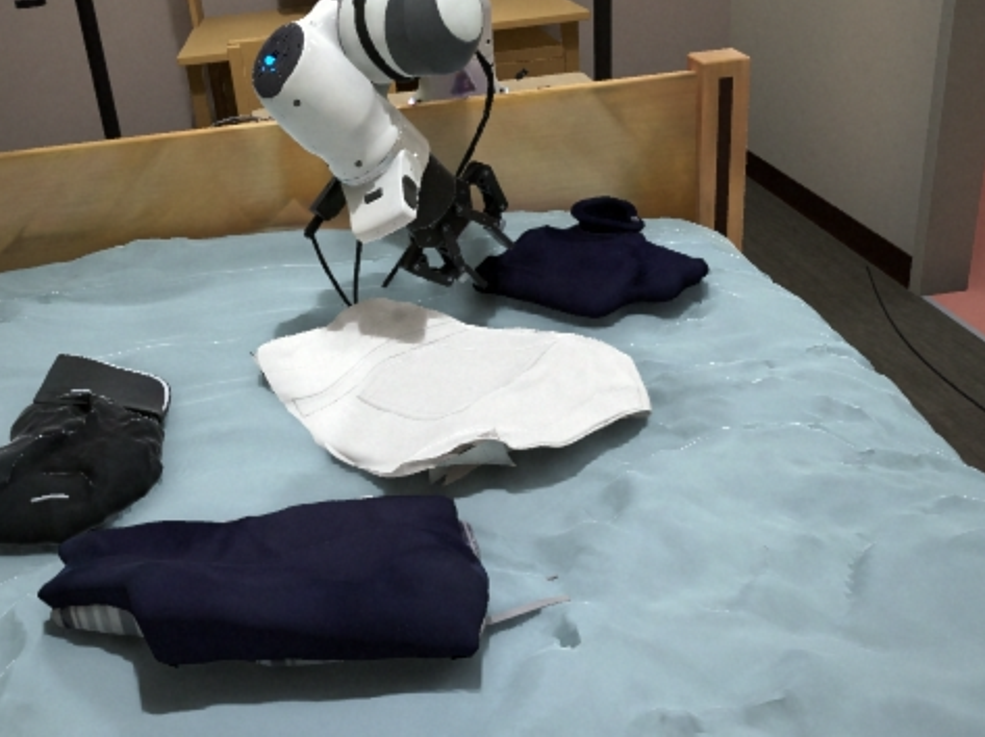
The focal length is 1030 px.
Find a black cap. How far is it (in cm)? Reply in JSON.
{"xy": [26, 490], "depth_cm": 82.1}
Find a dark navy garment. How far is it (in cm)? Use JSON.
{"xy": [579, 284], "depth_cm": 110.5}
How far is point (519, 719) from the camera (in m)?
0.60
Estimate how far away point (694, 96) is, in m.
1.34
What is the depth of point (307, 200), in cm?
134.2
